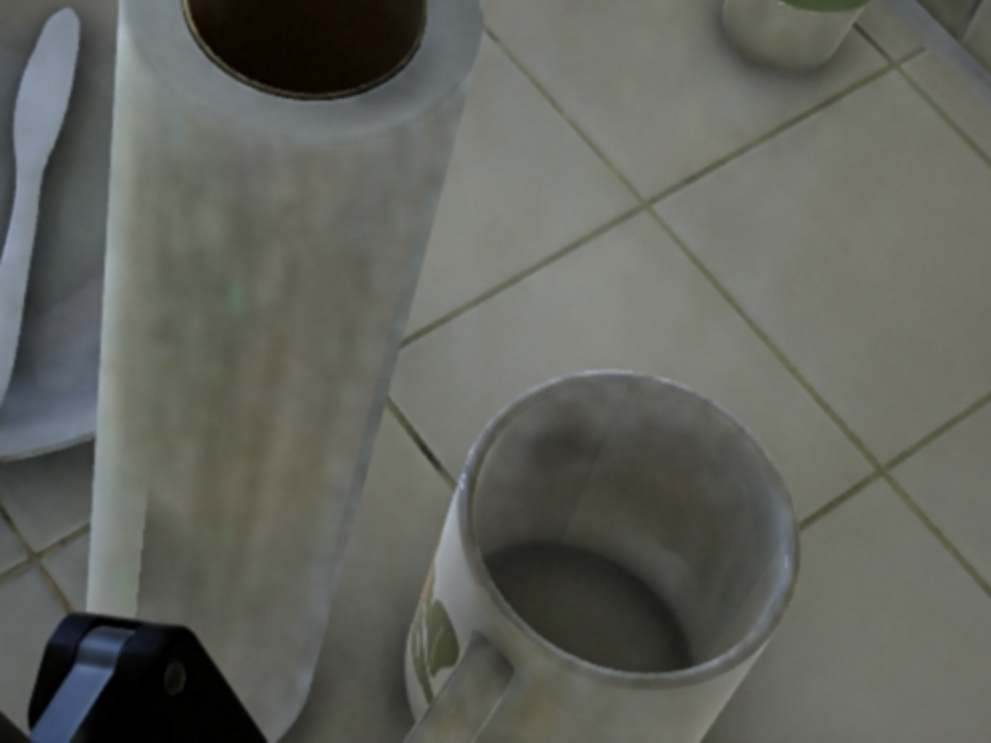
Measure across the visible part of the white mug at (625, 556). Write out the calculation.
Actual span ≈ 8.7 cm
Endpoints: (435, 556), (801, 556)
Span in pixels = 801 - 435 = 366 px
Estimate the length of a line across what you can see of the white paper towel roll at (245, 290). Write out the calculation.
Actual span ≈ 5.9 cm
Endpoints: (107, 254), (404, 333)
Span in pixels = √((404 - 107)² + (333 - 254)²) = 307 px
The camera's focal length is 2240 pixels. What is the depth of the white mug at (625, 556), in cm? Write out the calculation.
Distance from the camera = focal length × actual span / span in pixels = 2240 × 8.7 / 366 = 53.2 cm
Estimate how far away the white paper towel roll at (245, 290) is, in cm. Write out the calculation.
Distance from the camera = focal length × actual span / span in pixels = 2240 × 5.9 / 307 = 43.0 cm
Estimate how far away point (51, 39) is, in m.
0.695
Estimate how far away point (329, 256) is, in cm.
38.4
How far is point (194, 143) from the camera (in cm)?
36.3
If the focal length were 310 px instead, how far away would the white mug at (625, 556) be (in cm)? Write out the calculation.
Distance from the camera = focal length × actual span / span in pixels = 310 × 8.7 / 366 = 7.4 cm
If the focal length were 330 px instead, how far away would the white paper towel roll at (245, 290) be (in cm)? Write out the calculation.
Distance from the camera = focal length × actual span / span in pixels = 330 × 5.9 / 307 = 6.3 cm
